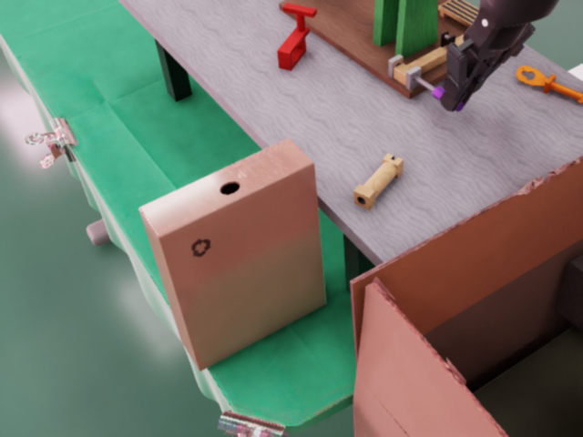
Input: Tell me the distance between the silver binder clip near (64, 134) and the point at (110, 134). (Unit: feet) Number only.
Output: 0.2
Input: Along the viewing direction, how far away is the small brown cardboard box near (240, 276)? (Unit: feet) Number only.
Output: 2.9
Input: The point at (197, 320) and the point at (110, 134): which one is nearer to the camera?
Output: point at (197, 320)
Input: does the camera sit more than 2 ft from the silver binder clip near (64, 134)
Output: yes
